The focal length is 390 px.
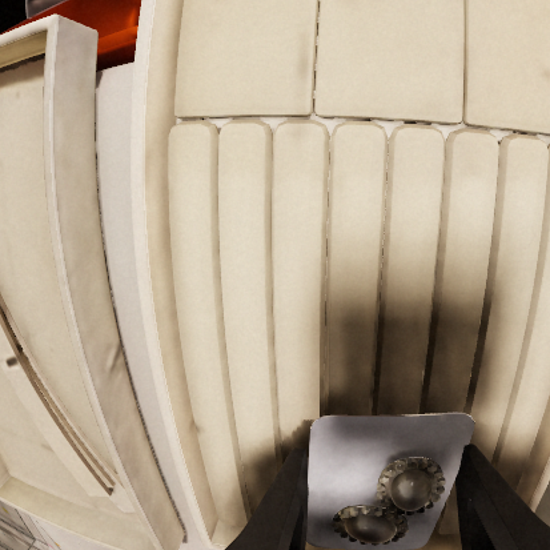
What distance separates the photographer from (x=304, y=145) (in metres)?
0.09

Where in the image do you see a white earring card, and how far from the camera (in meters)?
(361, 481), 0.096 meters

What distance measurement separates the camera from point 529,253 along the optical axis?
89mm

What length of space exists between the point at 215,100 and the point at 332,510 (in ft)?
0.40

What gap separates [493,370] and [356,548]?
74mm

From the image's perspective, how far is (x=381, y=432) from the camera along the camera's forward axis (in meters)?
0.09

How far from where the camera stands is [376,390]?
11.3 cm

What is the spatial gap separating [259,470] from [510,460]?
0.09 metres

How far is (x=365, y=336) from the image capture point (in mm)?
105

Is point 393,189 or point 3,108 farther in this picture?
point 3,108

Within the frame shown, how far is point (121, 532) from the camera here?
0.17 metres

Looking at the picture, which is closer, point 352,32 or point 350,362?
point 352,32

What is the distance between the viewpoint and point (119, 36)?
0.471ft

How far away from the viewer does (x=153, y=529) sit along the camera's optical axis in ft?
0.47

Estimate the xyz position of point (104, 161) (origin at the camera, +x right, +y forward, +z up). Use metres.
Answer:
(-0.059, 0.120, 0.036)

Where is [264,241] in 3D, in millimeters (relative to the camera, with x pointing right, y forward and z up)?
(-3, 104, 9)

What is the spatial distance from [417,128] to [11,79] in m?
0.15

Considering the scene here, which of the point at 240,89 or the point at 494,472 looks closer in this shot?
the point at 494,472

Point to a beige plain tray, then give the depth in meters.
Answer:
[24, 165], 0.123 meters
